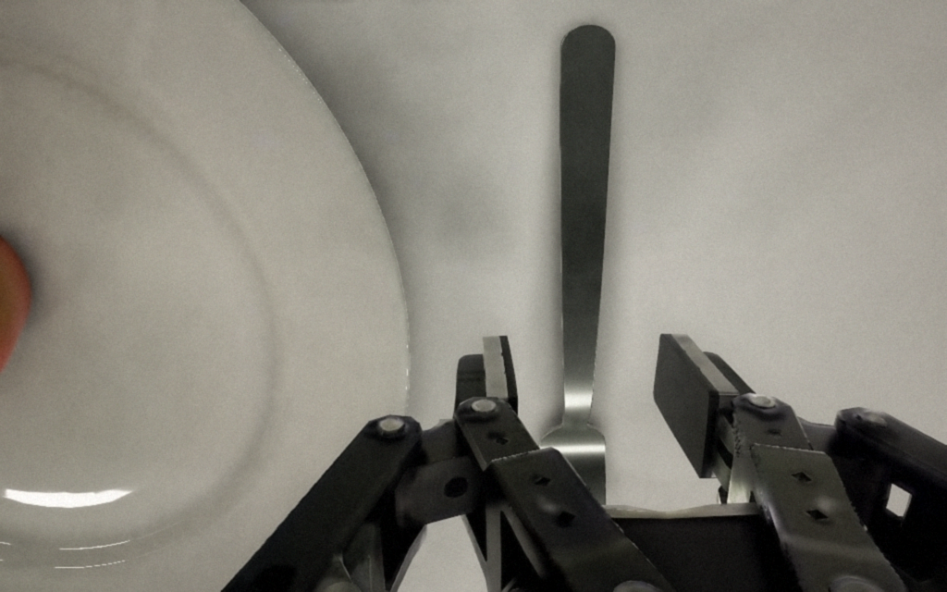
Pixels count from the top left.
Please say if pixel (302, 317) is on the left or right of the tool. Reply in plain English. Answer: From the hand's current position, pixel (302, 317) is to the left.
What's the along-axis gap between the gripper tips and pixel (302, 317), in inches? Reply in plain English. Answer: The forward offset of pixel (302, 317) from the gripper's fingertips along the gripper's pointing direction is 0.5 in.
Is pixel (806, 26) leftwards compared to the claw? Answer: no
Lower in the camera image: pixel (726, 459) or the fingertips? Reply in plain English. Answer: Pixel (726, 459) is lower in the camera image.
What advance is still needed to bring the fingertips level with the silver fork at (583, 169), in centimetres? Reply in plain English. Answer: Projected onto the approach axis, the distance from the fingertips to the silver fork at (583, 169) comes to 3.0 cm.
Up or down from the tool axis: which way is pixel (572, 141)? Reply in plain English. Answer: For pointing at pixel (572, 141), the required vertical shift in the end effector's frame is up.
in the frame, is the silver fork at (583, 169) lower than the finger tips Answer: No.
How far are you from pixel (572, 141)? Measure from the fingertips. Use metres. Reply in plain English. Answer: Distance from the claw tips to pixel (572, 141) is estimated at 0.067 m.
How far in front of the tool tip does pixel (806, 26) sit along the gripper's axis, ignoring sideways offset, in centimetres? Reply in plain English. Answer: Along the tool axis, pixel (806, 26) sits beyond the tool tip by 3.6 cm.
